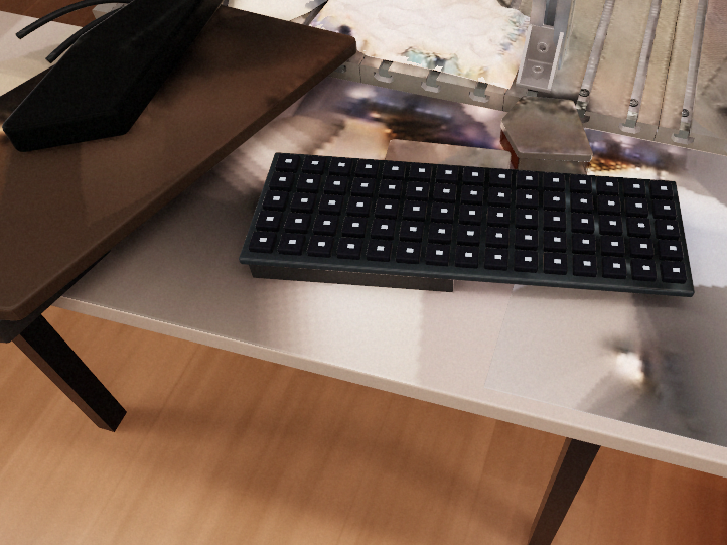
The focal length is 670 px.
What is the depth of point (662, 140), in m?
0.518
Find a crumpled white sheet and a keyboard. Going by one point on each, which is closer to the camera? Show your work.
Crumpled white sheet: at (474, 40), depth ≈ 55.3 cm
Keyboard: at (392, 241), depth ≈ 43.0 cm
Comparison: 43.0 < 55.3
Closer: keyboard
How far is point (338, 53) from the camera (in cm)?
52.5
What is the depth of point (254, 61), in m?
0.515
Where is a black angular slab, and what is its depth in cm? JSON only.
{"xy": [107, 69], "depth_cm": 47.1}
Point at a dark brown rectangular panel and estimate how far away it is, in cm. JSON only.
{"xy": [18, 235], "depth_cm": 41.3}
